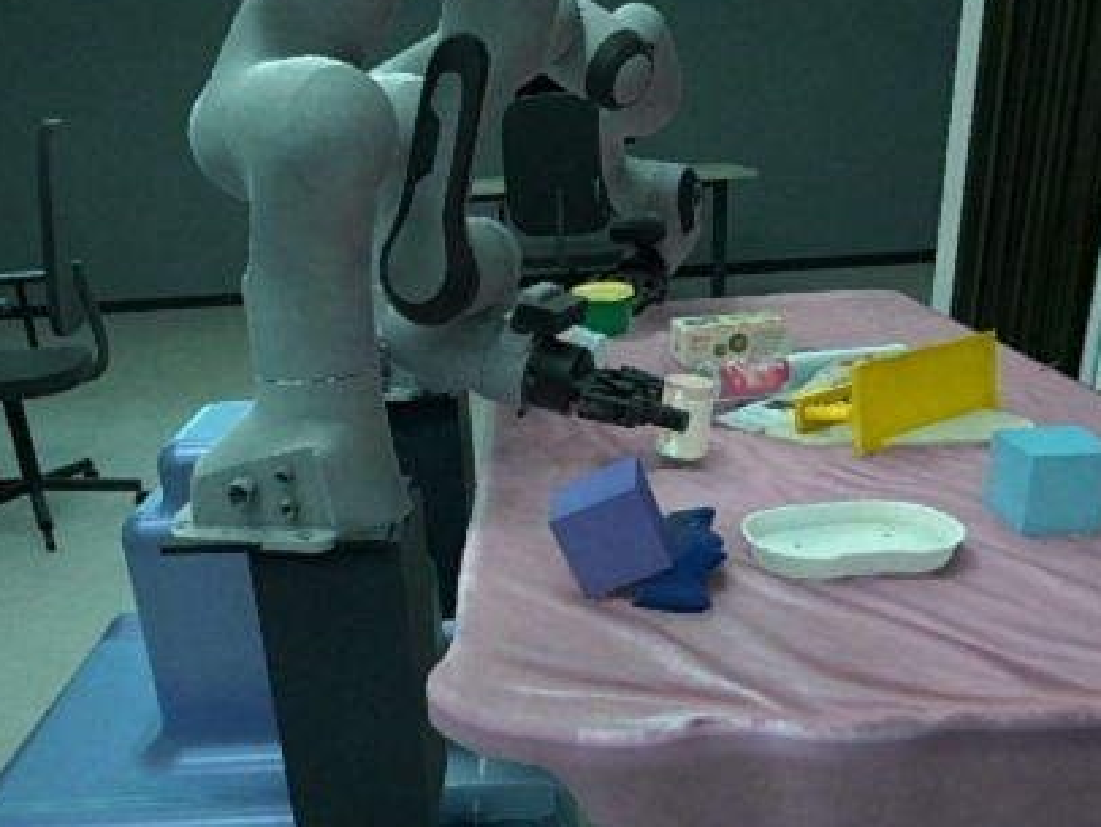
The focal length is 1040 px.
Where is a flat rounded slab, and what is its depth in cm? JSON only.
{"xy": [972, 421], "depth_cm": 111.3}
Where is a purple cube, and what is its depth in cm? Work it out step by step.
Position in the image: (608, 521)
Endpoints: (561, 549), (658, 509)
Size in pixels = √((658 - 561)² + (549 - 509)²) = 105 px
Actual size ≈ 8.2 cm
Depth = focal length · actual size / size in pixels = 1040 · 8.2 / 105 = 81.2 cm
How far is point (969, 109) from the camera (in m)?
2.238
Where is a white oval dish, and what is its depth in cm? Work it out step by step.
Position in the image: (804, 530)
Endpoints: (751, 547), (964, 530)
Size in pixels = √((964 - 751)² + (547 - 530)²) = 214 px
Actual size ≈ 17.0 cm
Depth = focal length · actual size / size in pixels = 1040 · 17.0 / 214 = 82.6 cm
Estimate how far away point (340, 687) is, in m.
0.988
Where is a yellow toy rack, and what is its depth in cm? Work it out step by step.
Position in the image: (888, 405)
Endpoints: (888, 355), (907, 433)
Size in pixels = √((907 - 888)² + (433 - 355)²) = 80 px
Actual size ≈ 8.7 cm
Depth = focal length · actual size / size in pixels = 1040 · 8.7 / 80 = 113.1 cm
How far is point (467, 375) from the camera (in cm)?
109.2
